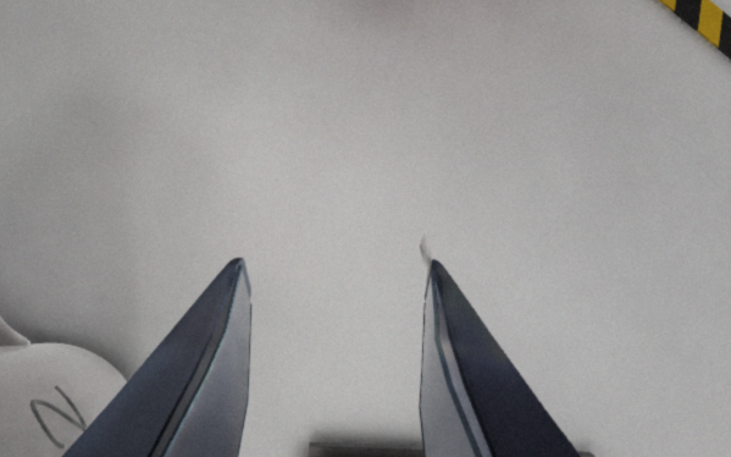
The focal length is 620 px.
1. Along the viewing direction, how far away is the spot at pixel x=636, y=61?
26.2 centimetres.
2. Report the depth value at the spot at pixel x=509, y=214.
25.4 centimetres.
3. Need depth of the spot at pixel x=441, y=148 from the camera.
25.4 centimetres.
4. Tell me the distance between the spot at pixel x=281, y=409 and the spot at pixel x=441, y=148.
12.3 centimetres.
5. From the camera, how far is the spot at pixel x=309, y=15?
25.5 centimetres.
6. From the camera, how far is the spot at pixel x=365, y=111?
25.4 centimetres.
